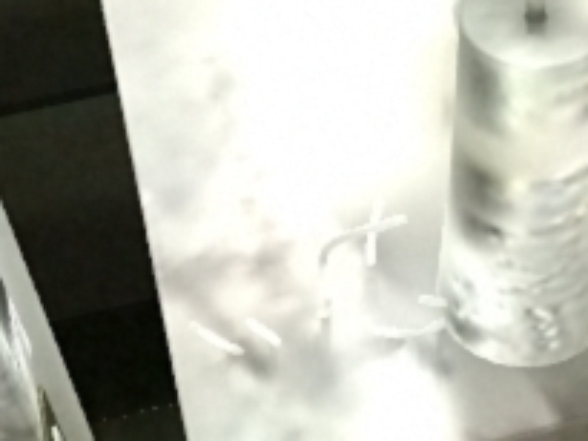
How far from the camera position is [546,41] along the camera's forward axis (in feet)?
1.808

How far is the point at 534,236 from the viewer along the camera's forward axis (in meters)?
0.611

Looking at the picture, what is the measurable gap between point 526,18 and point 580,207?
0.309ft

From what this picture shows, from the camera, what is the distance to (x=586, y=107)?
56.3 centimetres

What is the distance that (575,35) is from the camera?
0.552m

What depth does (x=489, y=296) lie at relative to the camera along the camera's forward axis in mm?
649

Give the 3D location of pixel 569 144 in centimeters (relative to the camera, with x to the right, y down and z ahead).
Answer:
(11.6, -3.2, 57.4)

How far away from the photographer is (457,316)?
2.224ft

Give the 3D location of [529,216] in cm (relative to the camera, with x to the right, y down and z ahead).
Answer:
(10.4, -0.2, 60.3)

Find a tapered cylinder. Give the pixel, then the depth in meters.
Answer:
(543, 184), 0.588 meters

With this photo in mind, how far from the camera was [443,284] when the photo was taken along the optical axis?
0.683 m

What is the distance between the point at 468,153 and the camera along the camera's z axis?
598 millimetres
